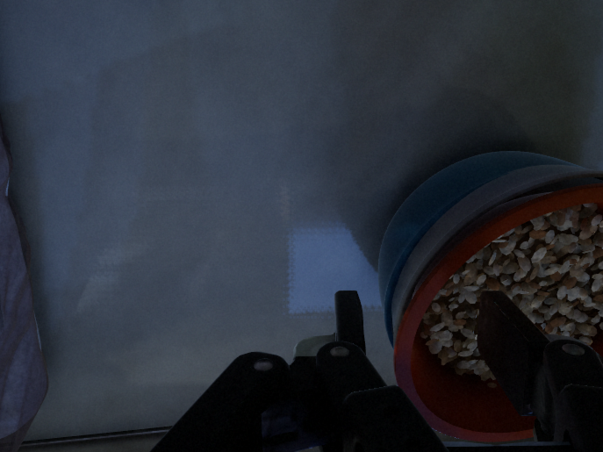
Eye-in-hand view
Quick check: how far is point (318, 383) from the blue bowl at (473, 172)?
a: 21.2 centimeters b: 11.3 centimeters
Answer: b
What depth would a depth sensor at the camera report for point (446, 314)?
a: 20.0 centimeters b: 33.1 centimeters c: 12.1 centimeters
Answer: a
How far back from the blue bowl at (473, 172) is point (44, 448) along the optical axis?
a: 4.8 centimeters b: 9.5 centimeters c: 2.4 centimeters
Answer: b
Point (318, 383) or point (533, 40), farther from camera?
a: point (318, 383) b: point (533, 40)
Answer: b
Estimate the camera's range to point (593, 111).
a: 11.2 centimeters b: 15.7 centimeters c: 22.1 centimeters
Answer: c
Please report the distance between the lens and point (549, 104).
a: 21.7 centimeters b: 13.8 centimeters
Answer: a
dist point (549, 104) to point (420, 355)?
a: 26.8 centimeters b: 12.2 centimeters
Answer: b
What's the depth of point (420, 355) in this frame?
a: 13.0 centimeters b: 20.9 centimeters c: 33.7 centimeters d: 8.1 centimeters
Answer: b
